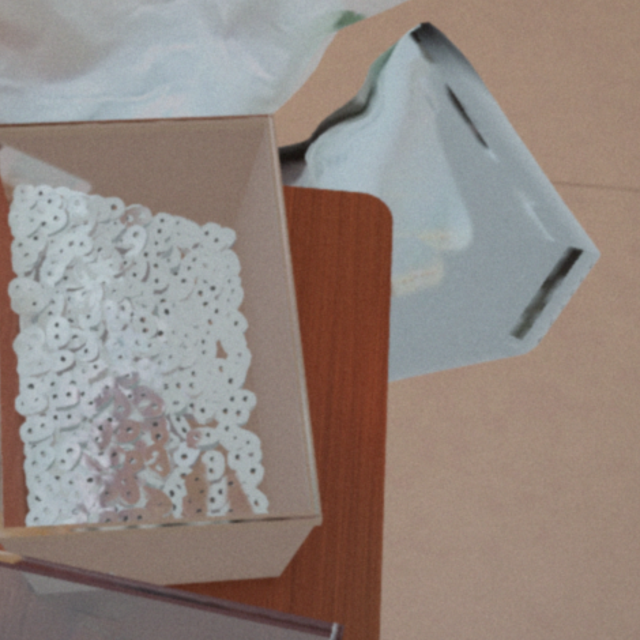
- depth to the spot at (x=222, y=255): 136 centimetres
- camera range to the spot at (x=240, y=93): 168 centimetres
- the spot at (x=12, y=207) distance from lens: 131 centimetres
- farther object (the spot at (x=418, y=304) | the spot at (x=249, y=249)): the spot at (x=418, y=304)
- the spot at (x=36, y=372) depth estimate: 126 centimetres
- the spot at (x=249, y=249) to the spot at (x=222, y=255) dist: 3 centimetres
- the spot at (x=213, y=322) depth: 134 centimetres
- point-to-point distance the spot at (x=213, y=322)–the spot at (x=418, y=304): 36 centimetres
